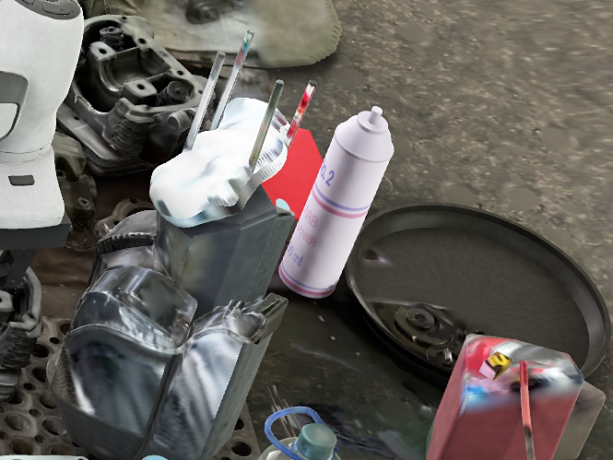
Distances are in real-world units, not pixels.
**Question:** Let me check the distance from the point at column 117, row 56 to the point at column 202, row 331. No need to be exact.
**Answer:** About 0.6 metres

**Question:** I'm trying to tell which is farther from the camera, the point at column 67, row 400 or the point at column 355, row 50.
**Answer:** The point at column 355, row 50

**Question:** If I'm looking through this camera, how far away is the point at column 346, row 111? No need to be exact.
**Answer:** About 3.9 metres

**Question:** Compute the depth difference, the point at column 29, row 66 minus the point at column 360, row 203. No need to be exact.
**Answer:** About -0.6 metres

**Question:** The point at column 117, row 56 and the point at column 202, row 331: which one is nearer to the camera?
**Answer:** The point at column 202, row 331

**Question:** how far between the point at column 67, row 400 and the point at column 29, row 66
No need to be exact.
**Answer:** About 0.4 metres

